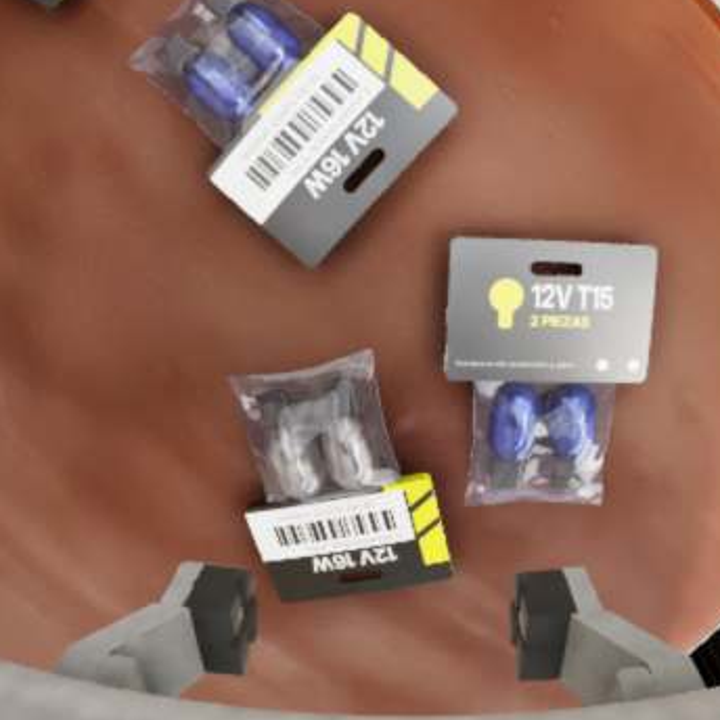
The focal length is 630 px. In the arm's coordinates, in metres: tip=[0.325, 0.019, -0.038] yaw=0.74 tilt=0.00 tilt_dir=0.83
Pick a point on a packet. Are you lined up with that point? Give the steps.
Packet: at (312, 513)
Where the gripper would land: (390, 476)
Gap right in the picture ~ -0.023 m
Gap up in the picture ~ -0.014 m
Picture right, in the arm's axes = (cos(yaw), sin(yaw)) = (cos(0.74), sin(0.74)) = (0.738, 0.674)
Picture up, in the arm's axes = (-sin(yaw), cos(yaw)) = (-0.674, 0.738)
Move = gap right * picture right + gap up * picture up = -0.023 * (0.738, 0.674) + (-0.014) * (-0.674, 0.738) = (-0.008, -0.026) m
New position = tip + move = (0.325, 0.019) + (-0.008, -0.026) = (0.317, -0.007) m
Distance to move = sqrt((-0.008)**2 + (-0.026)**2) = 0.027 m
Lined up (within 0.02 m)? 0.027 >= 0.02, so no
